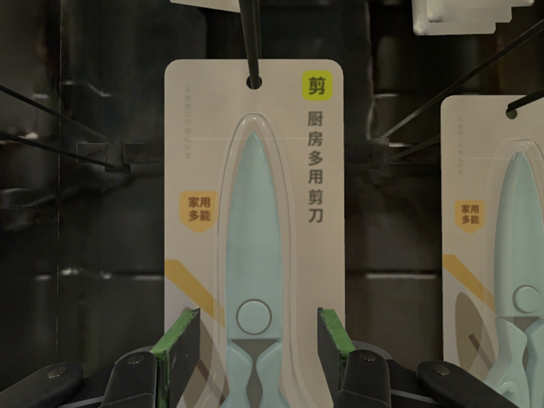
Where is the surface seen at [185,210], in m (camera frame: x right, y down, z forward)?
(-0.046, 0.003, 0.127)

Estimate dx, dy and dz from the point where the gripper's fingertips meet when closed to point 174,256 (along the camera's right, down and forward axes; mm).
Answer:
(-45, -35, 4)

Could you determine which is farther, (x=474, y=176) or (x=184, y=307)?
(x=474, y=176)

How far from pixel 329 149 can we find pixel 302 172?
0.02 m

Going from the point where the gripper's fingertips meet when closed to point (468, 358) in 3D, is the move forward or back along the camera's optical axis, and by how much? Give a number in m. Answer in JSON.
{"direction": "forward", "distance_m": 0.036}

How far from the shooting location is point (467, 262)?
0.16m

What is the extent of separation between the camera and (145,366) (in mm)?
71

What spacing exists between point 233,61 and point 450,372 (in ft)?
0.51

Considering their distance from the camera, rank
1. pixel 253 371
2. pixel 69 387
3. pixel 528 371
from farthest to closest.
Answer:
1. pixel 528 371
2. pixel 253 371
3. pixel 69 387

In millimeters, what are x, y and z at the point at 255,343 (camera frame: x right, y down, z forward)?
(-8, 71, 123)

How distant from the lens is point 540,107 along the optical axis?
0.16 meters

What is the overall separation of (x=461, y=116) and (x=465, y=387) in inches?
6.45

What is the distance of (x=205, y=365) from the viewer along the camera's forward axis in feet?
0.41

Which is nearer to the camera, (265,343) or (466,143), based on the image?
(265,343)

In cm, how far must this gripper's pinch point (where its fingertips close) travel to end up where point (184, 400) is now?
5.6

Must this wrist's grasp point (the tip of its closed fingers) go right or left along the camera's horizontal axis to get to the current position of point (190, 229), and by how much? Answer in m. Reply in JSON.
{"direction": "left", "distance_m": 0.037}

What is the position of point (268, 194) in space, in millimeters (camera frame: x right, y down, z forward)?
(-2, -5, 120)

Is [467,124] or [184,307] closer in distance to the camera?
[184,307]

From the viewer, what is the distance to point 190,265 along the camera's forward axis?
127 millimetres

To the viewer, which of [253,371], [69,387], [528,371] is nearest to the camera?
[69,387]

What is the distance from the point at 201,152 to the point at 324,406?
0.15 m

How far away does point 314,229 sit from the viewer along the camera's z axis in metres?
0.13

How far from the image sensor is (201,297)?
0.415ft

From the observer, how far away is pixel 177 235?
12.7 cm

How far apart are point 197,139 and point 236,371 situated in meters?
0.12

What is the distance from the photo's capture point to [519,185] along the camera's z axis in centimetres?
15.3
